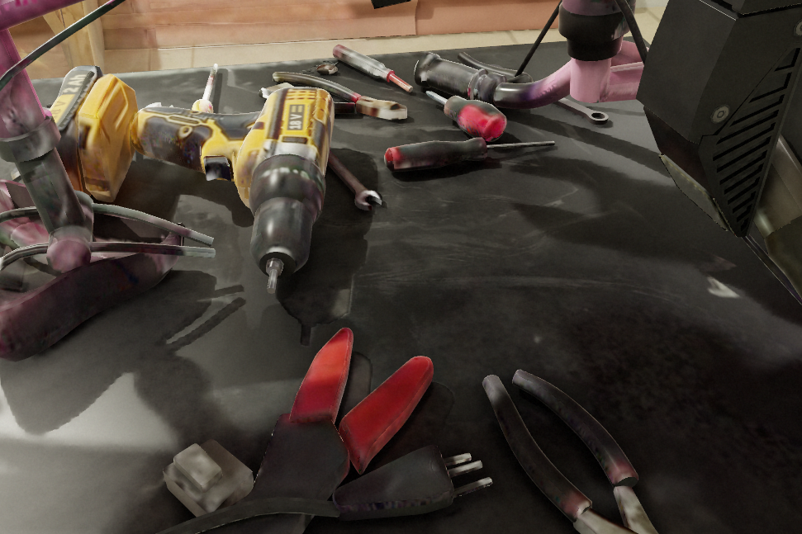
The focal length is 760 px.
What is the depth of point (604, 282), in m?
0.503
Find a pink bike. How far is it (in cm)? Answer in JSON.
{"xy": [29, 263], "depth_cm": 50.6}
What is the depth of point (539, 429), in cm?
41.0
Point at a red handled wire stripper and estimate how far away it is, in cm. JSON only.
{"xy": [309, 454], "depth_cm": 38.4}
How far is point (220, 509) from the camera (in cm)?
35.4
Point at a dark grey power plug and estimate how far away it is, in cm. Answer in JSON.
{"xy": [406, 481], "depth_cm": 36.5}
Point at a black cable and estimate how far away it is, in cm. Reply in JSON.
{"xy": [317, 507], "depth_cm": 35.9}
